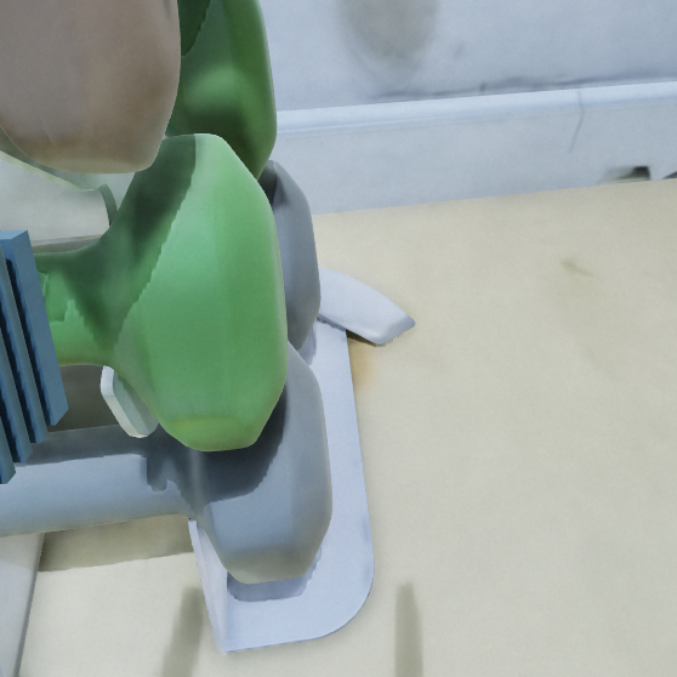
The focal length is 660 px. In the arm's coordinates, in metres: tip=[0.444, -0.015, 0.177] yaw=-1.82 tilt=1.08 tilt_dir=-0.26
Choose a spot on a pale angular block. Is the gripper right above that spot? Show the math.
Pale angular block: pixel (341, 291)
Where the gripper would land: below the image
Offset right in the image ≈ -0.018 m
Offset up in the image ≈ 0.211 m
Image right, in the arm's axes = (cos(yaw), sin(yaw)) = (cos(-1.82), sin(-1.82)) = (-0.247, -0.969)
Image up, in the arm's axes = (-sin(yaw), cos(yaw)) = (0.969, -0.247)
Move = offset right × image right + offset up × image up = -0.018 × (-0.247, -0.969) + 0.211 × (0.969, -0.247) = (0.209, -0.035) m
New position = tip + move = (0.444, -0.015) + (0.209, -0.035) = (0.653, -0.050) m
Distance to move = √(0.209² + (-0.035)²) = 0.212 m
Lined up (within 0.02 m)? 0.212 ≥ 0.02, so no
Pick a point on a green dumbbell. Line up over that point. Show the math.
Green dumbbell: pixel (203, 364)
Where the gripper would land: below the image
Offset right in the image ≈ -0.039 m
Offset up in the image ≈ 0.035 m
Image right, in the arm's axes = (cos(yaw), sin(yaw)) = (cos(-1.82), sin(-1.82)) = (-0.247, -0.969)
Image up, in the arm's axes = (-sin(yaw), cos(yaw)) = (0.969, -0.247)
Move = offset right × image right + offset up × image up = -0.039 × (-0.247, -0.969) + 0.035 × (0.969, -0.247) = (0.044, 0.029) m
New position = tip + move = (0.444, -0.015) + (0.044, 0.029) = (0.488, 0.014) m
Distance to move = √(0.044² + 0.029²) = 0.053 m
Lined up to begin with (within 0.02 m)? 0.053 ≥ 0.02, so no
